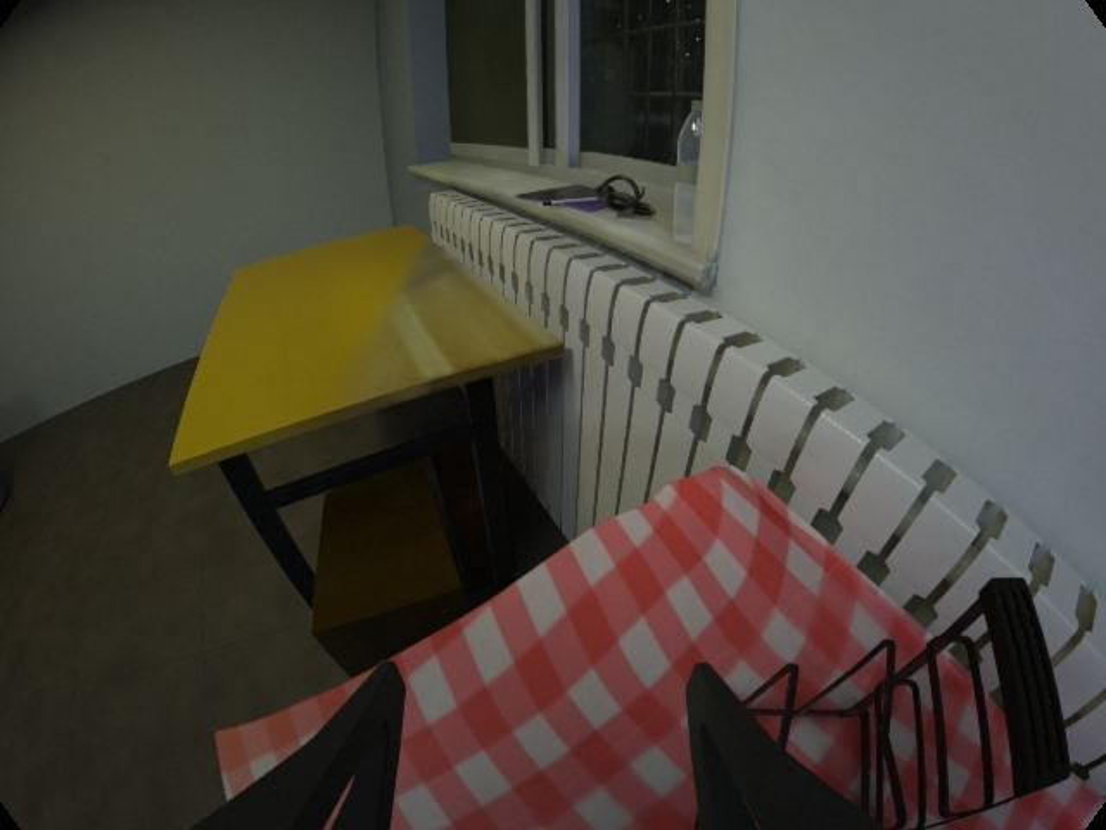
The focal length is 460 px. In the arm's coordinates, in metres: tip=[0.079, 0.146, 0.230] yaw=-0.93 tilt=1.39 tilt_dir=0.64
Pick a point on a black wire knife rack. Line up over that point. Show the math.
Black wire knife rack: at (1008, 619)
Where the gripper would land: (553, 793)
Gap right in the image ≈ 0.226 m
Gap up in the image ≈ 0.004 m
Image right, in the arm's axes = (cos(yaw), sin(yaw)) = (cos(-0.93), sin(-0.93)) = (0.598, -0.802)
Image up, in the arm's axes = (-sin(yaw), cos(yaw)) = (0.802, 0.598)
Move = gap right · image right + gap up · image up = 0.226 · (0.598, -0.802) + 0.004 · (0.802, 0.598) = (0.138, -0.179) m
Goal = tip + move = (0.079, 0.146) + (0.138, -0.179) = (0.217, -0.033) m
Distance to move = √(0.138² + (-0.179)²) = 0.226 m
Lined up before the move (within 0.02 m)? 0.226 ≥ 0.02, so no
